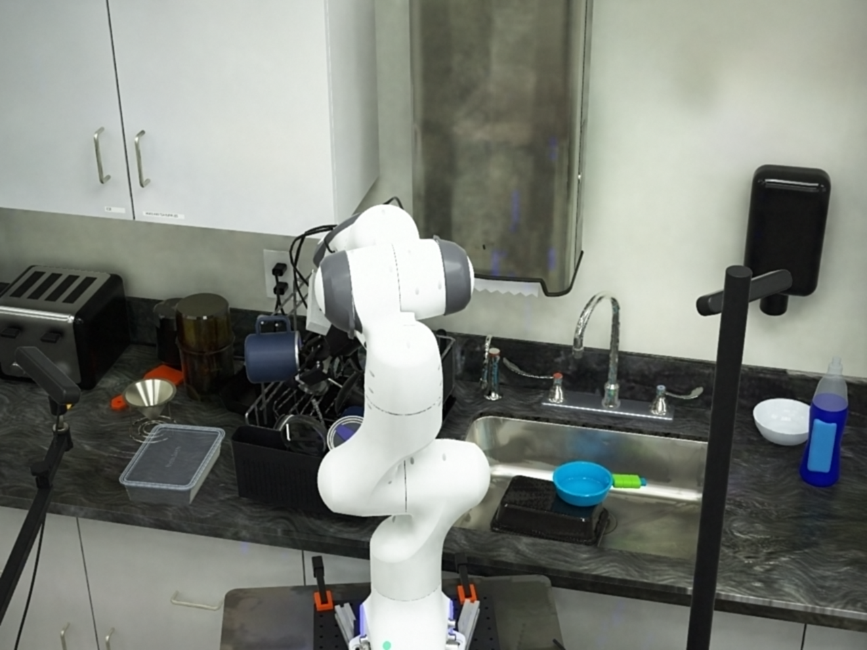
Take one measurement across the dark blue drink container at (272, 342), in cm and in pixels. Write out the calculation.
Actual size: about 11.8 cm
Opposite edges: (270, 316), (275, 381)
Apparent size = sqrt((275 - 270)^2 + (381 - 316)^2) = 65 px
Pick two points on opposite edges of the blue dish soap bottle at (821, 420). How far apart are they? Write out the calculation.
Actual size: about 6.6 cm
Opposite edges: (808, 419), (845, 424)
Apparent size = sqrt((845 - 808)^2 + (424 - 419)^2) = 37 px
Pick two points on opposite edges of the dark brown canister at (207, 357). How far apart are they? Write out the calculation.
Actual size: about 10.9 cm
Opposite edges: (181, 359), (233, 356)
Apparent size = sqrt((233 - 181)^2 + (359 - 356)^2) = 52 px
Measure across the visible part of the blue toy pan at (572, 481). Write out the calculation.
Actual size: about 18.7 cm
Opposite edges: (554, 483), (646, 483)
Apparent size = 646 - 554 = 92 px
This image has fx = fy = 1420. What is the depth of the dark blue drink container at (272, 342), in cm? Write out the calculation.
Distance from the camera = focal length * actual size / apparent size = 1420 * 11.8 / 65 = 257.8 cm
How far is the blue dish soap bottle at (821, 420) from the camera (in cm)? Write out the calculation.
Distance from the camera = focal length * actual size / apparent size = 1420 * 6.6 / 37 = 253.3 cm
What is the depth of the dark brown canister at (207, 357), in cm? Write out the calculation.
Distance from the camera = focal length * actual size / apparent size = 1420 * 10.9 / 52 = 297.7 cm
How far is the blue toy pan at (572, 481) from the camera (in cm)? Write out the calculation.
Distance from the camera = focal length * actual size / apparent size = 1420 * 18.7 / 92 = 288.6 cm
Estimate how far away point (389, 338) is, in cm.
191.8
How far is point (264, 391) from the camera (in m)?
2.680
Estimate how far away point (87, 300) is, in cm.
299.3
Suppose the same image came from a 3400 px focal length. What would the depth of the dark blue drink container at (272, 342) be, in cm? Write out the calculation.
Distance from the camera = focal length * actual size / apparent size = 3400 * 11.8 / 65 = 617.2 cm
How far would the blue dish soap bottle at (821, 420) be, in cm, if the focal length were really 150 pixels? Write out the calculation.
Distance from the camera = focal length * actual size / apparent size = 150 * 6.6 / 37 = 26.8 cm
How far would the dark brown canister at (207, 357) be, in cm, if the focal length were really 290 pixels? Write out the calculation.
Distance from the camera = focal length * actual size / apparent size = 290 * 10.9 / 52 = 60.8 cm
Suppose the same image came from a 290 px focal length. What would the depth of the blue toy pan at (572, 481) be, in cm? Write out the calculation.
Distance from the camera = focal length * actual size / apparent size = 290 * 18.7 / 92 = 58.9 cm
